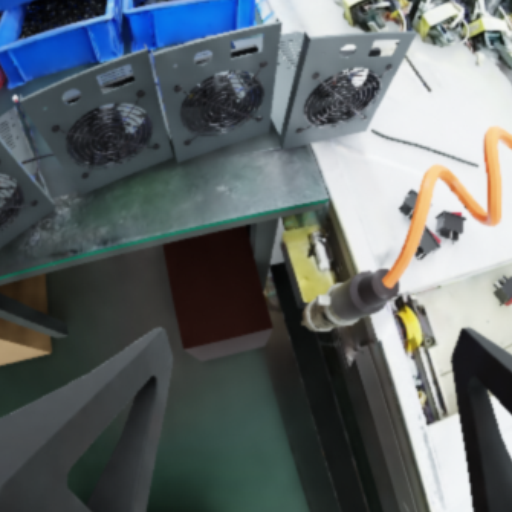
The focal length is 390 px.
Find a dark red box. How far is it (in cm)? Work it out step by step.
Pixel: (202, 304)
Edge pixels: (174, 304), (261, 284)
Apparent span = sqrt((261 - 174)**2 + (304 - 284)**2) = 89 px
Physical span ~ 18.9 cm
Distance = focal length * physical span / apparent span = 390 * 18.9 / 89 = 82.8 cm
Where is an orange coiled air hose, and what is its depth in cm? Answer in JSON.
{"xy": [440, 173], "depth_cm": 24.6}
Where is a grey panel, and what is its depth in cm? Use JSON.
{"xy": [219, 101], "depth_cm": 36.2}
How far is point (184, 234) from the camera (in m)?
0.42
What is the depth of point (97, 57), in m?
0.46
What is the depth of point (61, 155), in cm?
32.2
